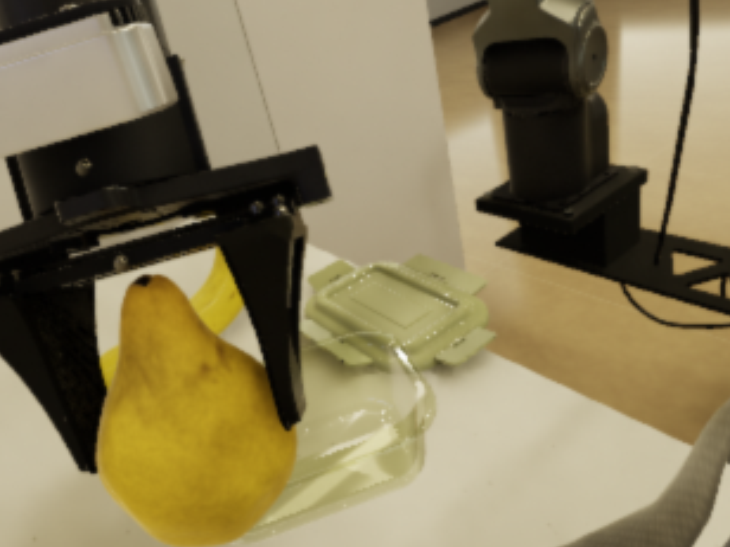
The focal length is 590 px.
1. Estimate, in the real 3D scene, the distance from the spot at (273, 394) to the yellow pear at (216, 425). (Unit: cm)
2.3
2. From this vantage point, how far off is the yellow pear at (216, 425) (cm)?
19.1
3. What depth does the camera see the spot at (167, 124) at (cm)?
19.2
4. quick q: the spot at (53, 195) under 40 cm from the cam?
yes
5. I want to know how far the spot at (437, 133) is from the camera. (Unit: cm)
129.7
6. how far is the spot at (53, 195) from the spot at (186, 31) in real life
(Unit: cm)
80.8
